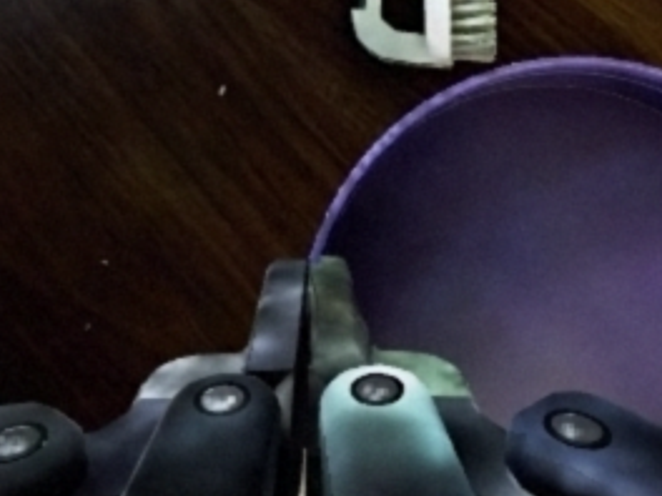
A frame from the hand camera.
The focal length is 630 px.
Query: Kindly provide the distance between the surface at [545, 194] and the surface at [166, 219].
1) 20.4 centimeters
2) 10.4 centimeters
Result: 1) 20.4 centimeters
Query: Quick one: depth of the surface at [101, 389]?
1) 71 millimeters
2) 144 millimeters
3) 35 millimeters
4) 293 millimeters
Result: 4) 293 millimeters
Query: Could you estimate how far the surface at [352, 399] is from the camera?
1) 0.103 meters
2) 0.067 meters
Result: 2) 0.067 meters
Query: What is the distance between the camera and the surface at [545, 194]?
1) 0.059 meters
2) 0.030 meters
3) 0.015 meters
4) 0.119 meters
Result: 4) 0.119 meters
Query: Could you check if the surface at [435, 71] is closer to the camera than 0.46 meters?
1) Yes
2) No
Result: 1) Yes
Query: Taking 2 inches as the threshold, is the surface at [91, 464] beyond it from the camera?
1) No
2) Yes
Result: 2) Yes
